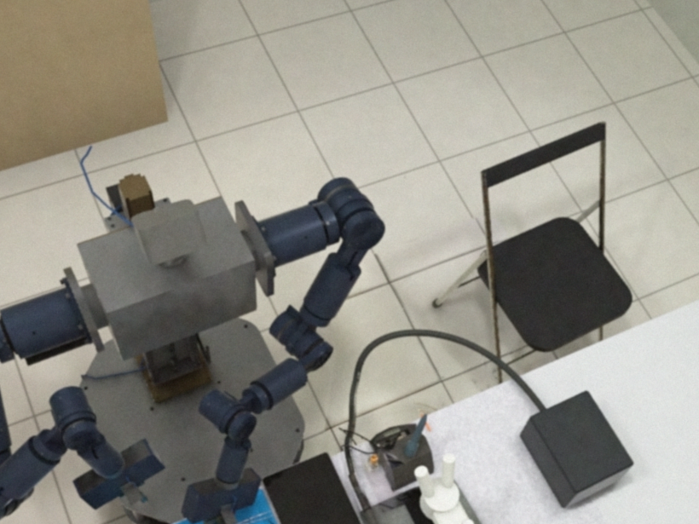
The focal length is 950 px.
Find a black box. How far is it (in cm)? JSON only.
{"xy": [561, 457], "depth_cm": 217.5}
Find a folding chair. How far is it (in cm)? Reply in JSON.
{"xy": [571, 283], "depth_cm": 297.9}
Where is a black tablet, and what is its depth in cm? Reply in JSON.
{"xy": [324, 504], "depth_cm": 215.7}
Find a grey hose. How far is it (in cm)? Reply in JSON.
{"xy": [404, 334], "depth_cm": 236.1}
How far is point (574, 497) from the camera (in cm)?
216.4
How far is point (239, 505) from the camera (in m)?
2.036
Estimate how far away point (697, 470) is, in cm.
234.2
